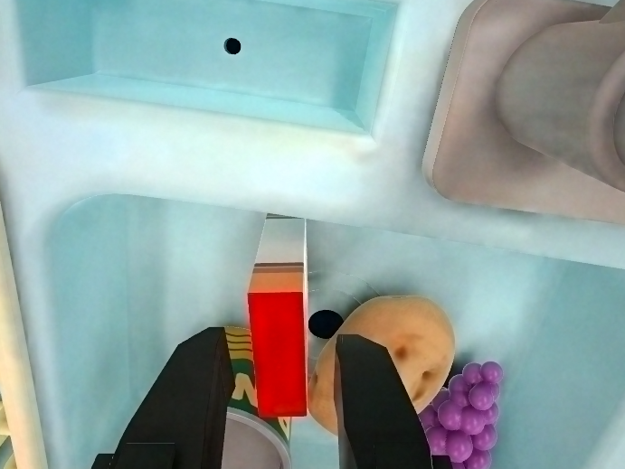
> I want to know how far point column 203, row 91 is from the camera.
5.4 inches
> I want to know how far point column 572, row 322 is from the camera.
7.3 inches
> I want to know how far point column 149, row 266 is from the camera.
7.7 inches
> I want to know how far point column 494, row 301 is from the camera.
8.1 inches
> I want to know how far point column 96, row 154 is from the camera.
4.6 inches
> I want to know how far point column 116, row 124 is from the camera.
4.4 inches
